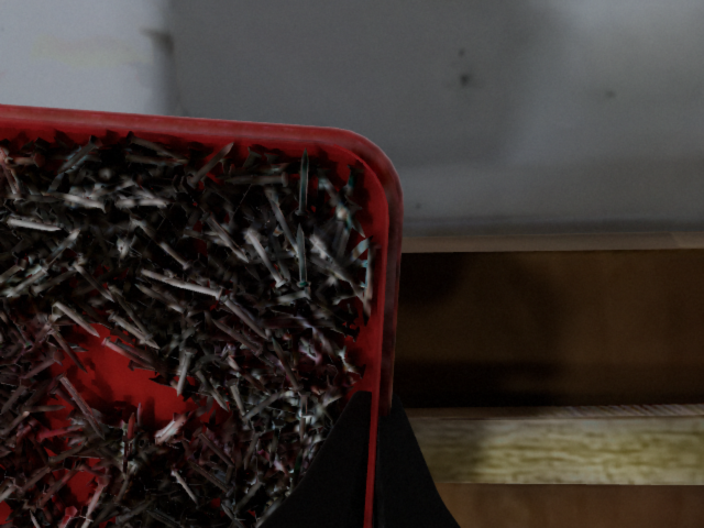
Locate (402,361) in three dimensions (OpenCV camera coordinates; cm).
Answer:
(1.5, 3.0, 17.0)

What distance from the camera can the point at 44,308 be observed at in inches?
4.67

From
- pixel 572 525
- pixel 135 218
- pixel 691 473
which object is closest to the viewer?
pixel 135 218

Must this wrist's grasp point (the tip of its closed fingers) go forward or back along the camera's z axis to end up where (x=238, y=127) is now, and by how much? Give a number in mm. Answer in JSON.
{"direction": "back", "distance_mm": 24}

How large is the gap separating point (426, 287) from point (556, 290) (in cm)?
3.6

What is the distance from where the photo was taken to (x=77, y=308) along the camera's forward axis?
4.58 inches

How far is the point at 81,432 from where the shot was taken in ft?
0.418

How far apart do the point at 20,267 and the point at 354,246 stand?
0.069m

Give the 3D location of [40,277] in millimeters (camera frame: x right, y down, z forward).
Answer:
(-65, 3, 115)

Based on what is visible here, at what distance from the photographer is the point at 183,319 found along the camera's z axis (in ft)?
0.369

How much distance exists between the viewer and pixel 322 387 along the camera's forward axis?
111mm

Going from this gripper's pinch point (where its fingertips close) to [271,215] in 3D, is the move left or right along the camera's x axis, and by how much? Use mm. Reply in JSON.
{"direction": "left", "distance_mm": 20}

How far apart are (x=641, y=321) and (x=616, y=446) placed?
0.112 feet

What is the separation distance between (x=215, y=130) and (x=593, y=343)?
120 mm

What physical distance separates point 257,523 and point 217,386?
3.3cm

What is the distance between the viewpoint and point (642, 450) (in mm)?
148

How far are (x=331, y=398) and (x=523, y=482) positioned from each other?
3.08 inches

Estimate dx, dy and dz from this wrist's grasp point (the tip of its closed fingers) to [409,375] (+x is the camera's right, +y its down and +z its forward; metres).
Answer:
(0.013, 0.005, 0.063)

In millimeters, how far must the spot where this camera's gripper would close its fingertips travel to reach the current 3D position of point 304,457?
20

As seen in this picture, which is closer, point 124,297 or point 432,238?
point 124,297

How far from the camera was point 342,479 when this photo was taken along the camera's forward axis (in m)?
0.074

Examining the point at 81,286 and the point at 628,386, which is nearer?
the point at 81,286

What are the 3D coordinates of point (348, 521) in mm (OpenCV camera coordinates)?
(0, 31, 66)

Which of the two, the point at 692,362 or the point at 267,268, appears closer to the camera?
the point at 267,268

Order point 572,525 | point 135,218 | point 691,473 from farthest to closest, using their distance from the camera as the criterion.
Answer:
point 572,525 > point 691,473 > point 135,218

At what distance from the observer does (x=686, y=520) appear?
0.161 metres

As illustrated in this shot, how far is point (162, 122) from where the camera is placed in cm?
8.6
